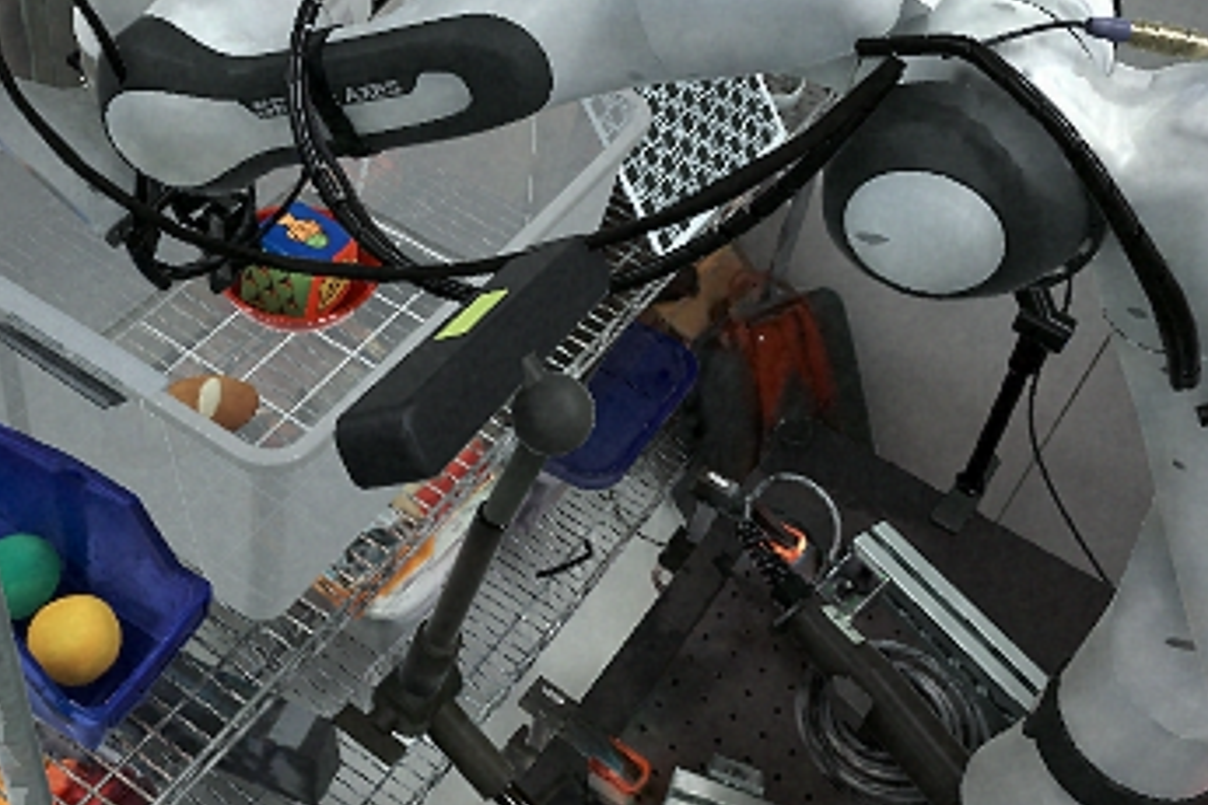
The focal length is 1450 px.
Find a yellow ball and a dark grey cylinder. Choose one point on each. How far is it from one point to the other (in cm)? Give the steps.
Yellow ball: at (68, 642), depth ≈ 105.6 cm
Dark grey cylinder: at (831, 645), depth ≈ 110.8 cm
Difference across the image ≈ 56.6 cm
Depth difference = 110.8 − 105.6 = 5.2 cm
Straight-line distance = √(difference across the image² + depth difference²) = √(56.6² + 5.2²) = 56.8 cm
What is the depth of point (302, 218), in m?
1.356
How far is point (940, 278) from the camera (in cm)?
61.7
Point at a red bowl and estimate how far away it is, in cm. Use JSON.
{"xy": [362, 292], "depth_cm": 139.4}
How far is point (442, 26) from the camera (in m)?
0.664
